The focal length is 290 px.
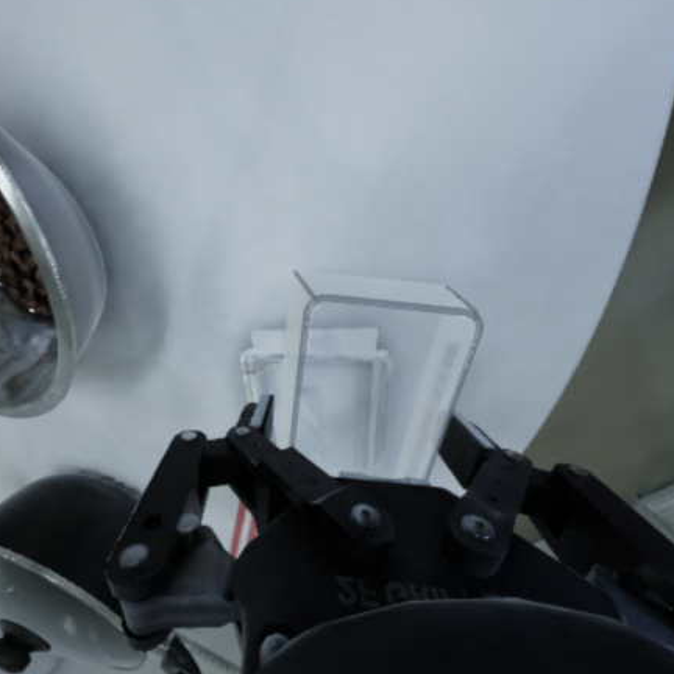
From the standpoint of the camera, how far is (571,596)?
61 millimetres

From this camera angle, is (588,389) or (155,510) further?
(588,389)

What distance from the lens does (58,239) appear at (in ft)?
0.464

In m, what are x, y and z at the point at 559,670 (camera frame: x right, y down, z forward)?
(0.021, 0.033, 0.026)

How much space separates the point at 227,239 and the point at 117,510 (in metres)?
0.300

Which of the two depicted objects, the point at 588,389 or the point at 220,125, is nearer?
the point at 220,125

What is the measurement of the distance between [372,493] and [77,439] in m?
0.360

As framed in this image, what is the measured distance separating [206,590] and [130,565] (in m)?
0.017

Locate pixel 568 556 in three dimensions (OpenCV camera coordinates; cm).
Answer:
(7.1, 7.3, 9.3)

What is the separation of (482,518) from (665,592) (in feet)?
0.145

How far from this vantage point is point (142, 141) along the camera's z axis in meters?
0.178

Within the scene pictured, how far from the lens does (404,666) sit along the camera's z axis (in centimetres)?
2.5

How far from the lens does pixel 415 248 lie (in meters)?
0.184

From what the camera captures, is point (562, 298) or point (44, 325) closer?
point (562, 298)

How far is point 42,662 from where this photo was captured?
0.485 m

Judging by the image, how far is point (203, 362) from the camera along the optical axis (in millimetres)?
216

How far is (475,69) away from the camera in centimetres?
16.4
